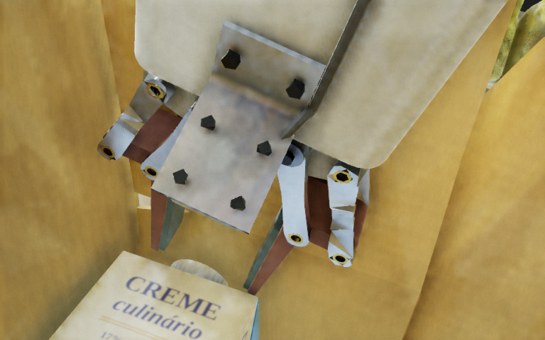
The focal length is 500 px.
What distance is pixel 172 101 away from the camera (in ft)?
0.546

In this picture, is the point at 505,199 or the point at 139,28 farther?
the point at 505,199

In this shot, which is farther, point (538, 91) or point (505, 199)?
point (505, 199)

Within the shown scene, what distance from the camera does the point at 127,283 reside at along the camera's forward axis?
0.782ft

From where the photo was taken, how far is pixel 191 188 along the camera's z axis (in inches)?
4.98

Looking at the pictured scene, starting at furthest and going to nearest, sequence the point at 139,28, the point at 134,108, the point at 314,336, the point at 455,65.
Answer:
1. the point at 314,336
2. the point at 134,108
3. the point at 139,28
4. the point at 455,65

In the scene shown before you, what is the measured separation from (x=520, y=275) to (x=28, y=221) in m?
0.208

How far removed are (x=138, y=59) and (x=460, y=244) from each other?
0.546ft

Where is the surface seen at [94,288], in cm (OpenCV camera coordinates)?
(-8.3, 5.5, 23.5)

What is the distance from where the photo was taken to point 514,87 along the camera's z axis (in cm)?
19.4

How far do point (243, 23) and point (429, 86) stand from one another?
1.88 inches

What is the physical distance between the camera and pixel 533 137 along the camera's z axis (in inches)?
7.69

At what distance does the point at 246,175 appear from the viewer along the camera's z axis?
129 millimetres

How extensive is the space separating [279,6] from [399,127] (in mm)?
44

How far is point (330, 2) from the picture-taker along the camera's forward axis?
0.112 metres

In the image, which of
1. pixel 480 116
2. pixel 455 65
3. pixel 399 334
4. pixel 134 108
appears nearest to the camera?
pixel 455 65

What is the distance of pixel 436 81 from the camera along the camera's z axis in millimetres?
120

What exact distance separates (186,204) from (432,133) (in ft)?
0.344

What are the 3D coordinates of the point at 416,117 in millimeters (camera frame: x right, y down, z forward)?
(38, -14, 132)

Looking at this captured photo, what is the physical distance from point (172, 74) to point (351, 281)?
5.78 inches

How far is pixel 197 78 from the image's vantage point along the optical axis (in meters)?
0.142

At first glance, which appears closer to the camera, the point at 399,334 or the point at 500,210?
the point at 500,210

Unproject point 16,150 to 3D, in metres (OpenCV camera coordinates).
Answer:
(-0.093, -0.007, 0.183)
